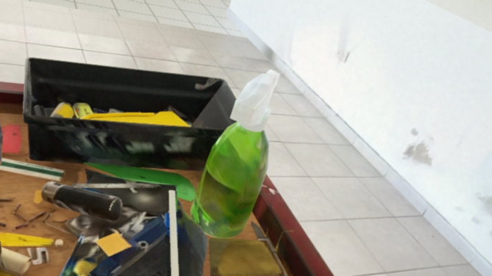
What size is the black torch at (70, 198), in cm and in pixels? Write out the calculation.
Actual span ≈ 10.0 cm
Endpoints: (41, 191), (121, 211)
Apparent span = √((121 − 41)² + (211 − 191)²) = 82 px
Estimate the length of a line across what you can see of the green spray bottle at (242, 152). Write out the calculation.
Actual span ≈ 6.7 cm
Endpoints: (215, 143), (268, 162)
Apparent span = √((268 − 215)² + (162 − 143)²) = 56 px
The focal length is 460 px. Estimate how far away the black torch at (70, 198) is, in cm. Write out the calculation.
Distance = focal length × actual span ÷ apparent span = 460 × 10.0 ÷ 82 = 56.1 cm
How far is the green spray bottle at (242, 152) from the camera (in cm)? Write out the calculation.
Distance = focal length × actual span ÷ apparent span = 460 × 6.7 ÷ 56 = 55.0 cm
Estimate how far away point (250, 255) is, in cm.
55.0
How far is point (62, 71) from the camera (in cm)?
68.0
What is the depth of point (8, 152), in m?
0.605
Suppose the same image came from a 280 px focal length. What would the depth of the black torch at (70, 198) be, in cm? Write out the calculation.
Distance = focal length × actual span ÷ apparent span = 280 × 10.0 ÷ 82 = 34.1 cm
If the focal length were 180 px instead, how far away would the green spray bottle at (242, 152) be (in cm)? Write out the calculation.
Distance = focal length × actual span ÷ apparent span = 180 × 6.7 ÷ 56 = 21.5 cm
